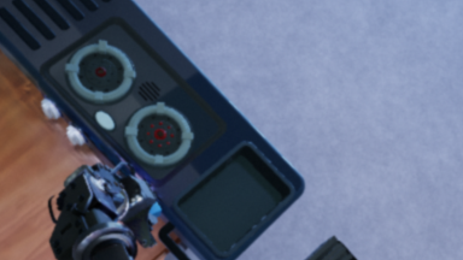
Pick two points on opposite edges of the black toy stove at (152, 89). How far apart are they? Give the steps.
True size ≈ 18.3 cm
Opposite edges: (91, 148), (188, 56)
Apparent size = √((188 − 91)² + (148 − 56)²) = 134 px
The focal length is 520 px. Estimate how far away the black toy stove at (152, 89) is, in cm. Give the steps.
Distance = focal length × true size ÷ apparent size = 520 × 18.3 ÷ 134 = 71.0 cm
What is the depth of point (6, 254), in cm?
64.1
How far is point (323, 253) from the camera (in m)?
0.732
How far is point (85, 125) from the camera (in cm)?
65.8
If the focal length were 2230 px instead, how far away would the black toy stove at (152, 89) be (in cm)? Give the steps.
Distance = focal length × true size ÷ apparent size = 2230 × 18.3 ÷ 134 = 304.5 cm
